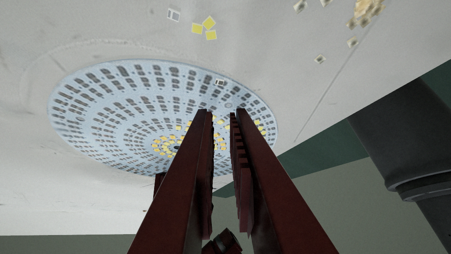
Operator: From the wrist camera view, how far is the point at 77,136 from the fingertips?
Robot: 9.3 cm.
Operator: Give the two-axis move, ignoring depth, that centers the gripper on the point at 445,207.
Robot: Right 36.7 cm, down 20.1 cm.
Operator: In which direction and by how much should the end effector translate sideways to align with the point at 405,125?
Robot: Right 35.7 cm.
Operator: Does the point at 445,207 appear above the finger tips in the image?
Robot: No.
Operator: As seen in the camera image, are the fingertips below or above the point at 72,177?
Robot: Above.
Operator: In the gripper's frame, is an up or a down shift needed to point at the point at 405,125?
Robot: Down.
